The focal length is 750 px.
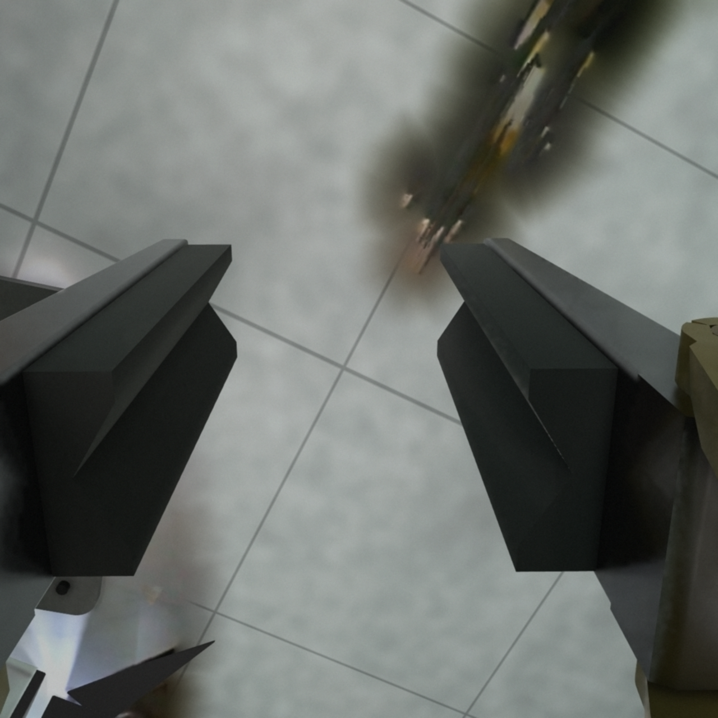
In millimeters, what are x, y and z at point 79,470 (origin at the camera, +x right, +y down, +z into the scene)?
(-25, 10, 68)

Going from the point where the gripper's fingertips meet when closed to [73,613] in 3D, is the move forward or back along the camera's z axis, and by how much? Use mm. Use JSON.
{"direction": "forward", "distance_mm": 881}

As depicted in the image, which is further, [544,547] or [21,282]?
[21,282]

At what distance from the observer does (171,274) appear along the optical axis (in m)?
0.103

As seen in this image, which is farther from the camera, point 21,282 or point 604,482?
point 21,282

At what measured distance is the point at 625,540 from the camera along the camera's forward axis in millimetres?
62

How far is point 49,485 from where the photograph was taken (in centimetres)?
6.6

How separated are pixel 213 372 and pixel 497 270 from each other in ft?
0.146

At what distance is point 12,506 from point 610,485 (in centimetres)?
5.1

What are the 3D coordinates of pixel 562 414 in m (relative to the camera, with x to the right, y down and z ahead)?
(0.018, 0.005, 0.065)

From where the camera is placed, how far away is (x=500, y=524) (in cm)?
7.7

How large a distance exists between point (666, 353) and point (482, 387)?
3.6cm

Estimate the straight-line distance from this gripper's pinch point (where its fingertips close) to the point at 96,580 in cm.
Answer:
98.0

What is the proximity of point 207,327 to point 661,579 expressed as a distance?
85mm

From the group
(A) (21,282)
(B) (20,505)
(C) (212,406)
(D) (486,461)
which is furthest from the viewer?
(A) (21,282)

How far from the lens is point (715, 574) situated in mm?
54

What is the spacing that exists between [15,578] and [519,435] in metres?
0.051

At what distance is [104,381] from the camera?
0.064 metres

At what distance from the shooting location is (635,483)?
0.060m

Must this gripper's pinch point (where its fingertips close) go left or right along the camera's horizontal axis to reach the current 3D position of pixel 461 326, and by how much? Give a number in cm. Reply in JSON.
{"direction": "right", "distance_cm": 2.1}

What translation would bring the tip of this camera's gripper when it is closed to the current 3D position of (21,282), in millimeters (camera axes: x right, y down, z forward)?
(-390, -79, 744)

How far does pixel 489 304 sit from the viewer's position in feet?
0.282

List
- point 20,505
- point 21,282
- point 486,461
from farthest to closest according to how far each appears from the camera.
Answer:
1. point 21,282
2. point 486,461
3. point 20,505

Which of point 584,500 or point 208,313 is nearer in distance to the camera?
point 584,500

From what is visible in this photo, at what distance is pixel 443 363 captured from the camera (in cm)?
12.4

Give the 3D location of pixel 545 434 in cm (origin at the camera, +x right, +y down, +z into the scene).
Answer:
(1.9, 0.8, 7.6)
